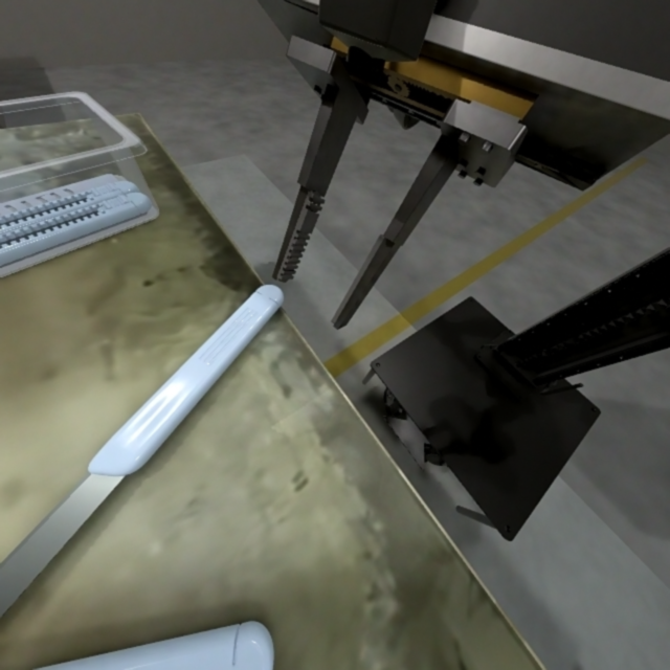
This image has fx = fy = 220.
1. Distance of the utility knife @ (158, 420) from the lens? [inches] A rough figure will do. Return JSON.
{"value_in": 5}
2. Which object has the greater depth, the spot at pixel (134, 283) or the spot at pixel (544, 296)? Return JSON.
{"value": "spot at pixel (544, 296)"}
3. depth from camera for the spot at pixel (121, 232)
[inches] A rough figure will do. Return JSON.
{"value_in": 8}
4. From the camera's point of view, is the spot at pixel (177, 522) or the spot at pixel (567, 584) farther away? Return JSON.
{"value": "spot at pixel (567, 584)"}
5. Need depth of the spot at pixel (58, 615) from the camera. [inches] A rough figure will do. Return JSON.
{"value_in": 4}
